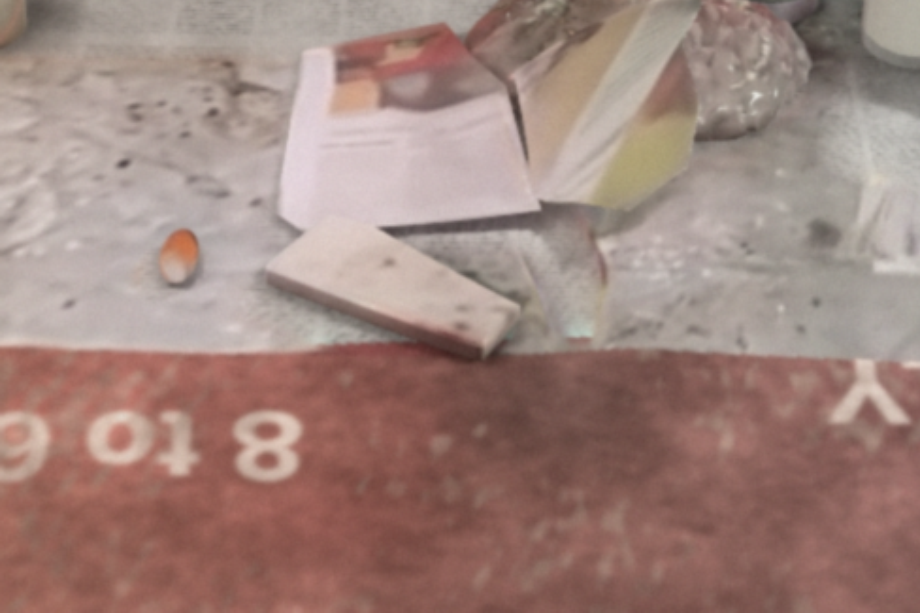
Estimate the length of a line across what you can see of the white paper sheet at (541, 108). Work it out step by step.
Physical size ≈ 27.3 cm
Edge pixels: (290, 125), (699, 98)
Size in the image = √((699 − 290)² + (125 − 98)²) = 410 px
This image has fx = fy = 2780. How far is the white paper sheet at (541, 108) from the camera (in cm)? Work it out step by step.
Depth = focal length × physical size / size in the image = 2780 × 27.3 / 410 = 185.1 cm
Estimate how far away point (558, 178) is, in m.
1.733
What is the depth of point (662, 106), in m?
1.744
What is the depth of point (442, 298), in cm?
164.3
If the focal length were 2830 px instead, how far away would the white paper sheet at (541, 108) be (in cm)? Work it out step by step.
Depth = focal length × physical size / size in the image = 2830 × 27.3 / 410 = 188.4 cm
